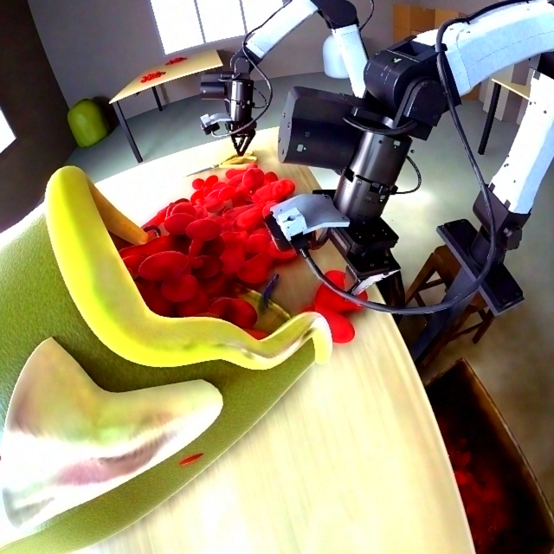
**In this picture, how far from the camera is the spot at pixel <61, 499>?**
Around 0.121 metres.

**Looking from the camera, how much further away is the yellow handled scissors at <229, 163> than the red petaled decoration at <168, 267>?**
Around 0.402 metres.

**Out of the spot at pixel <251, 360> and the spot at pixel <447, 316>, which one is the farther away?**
The spot at pixel <447, 316>.

